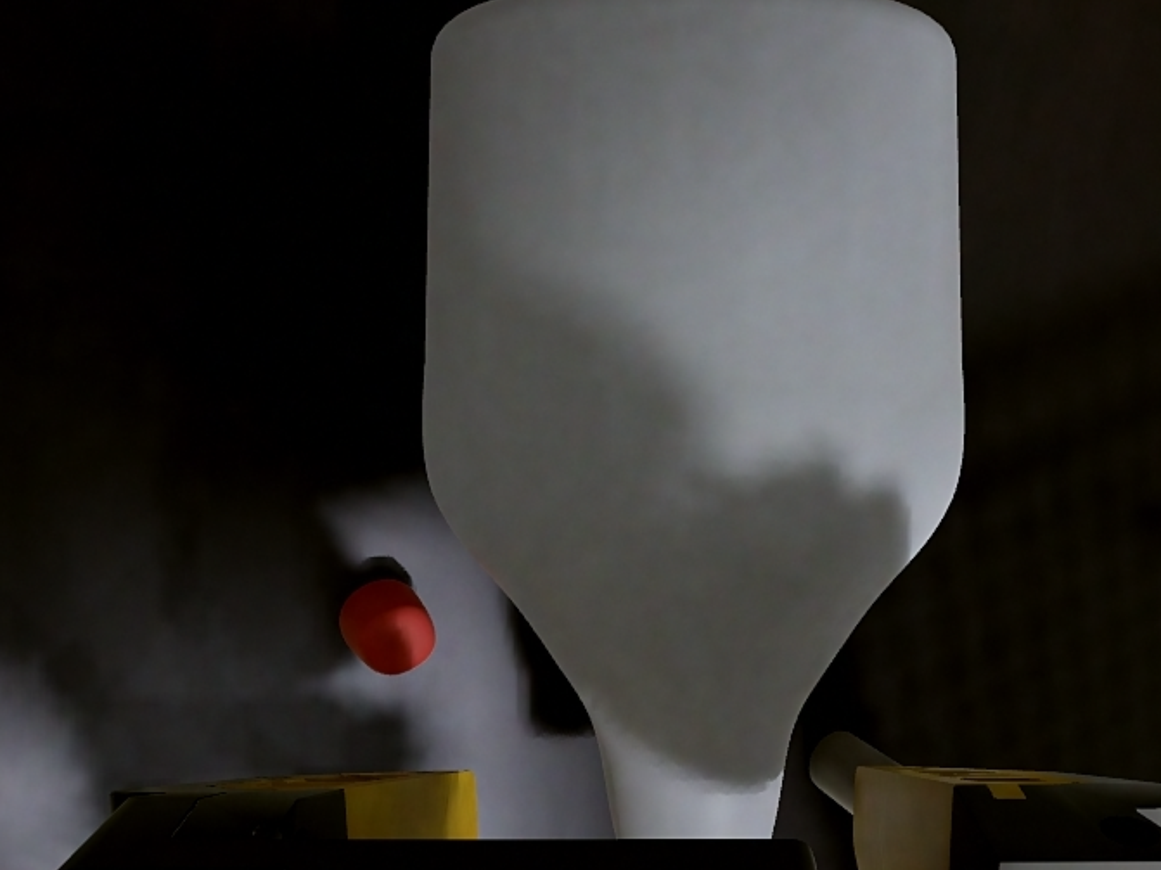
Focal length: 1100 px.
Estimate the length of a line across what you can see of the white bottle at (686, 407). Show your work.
True span ≈ 8.2 cm
Edge pixels: (422, 407), (963, 407)
Apparent span = 963 - 422 = 541 px
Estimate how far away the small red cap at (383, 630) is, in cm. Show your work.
True span ≈ 1.6 cm
Edge pixels: (353, 651), (423, 604)
Apparent span = √((423 - 353)² + (651 - 604)²) = 84 px
Depth = focal length × true span / apparent span = 1100 × 1.6 / 84 = 21.0 cm
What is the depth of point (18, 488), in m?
0.180
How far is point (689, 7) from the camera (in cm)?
13.9
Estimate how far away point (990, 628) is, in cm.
30.0
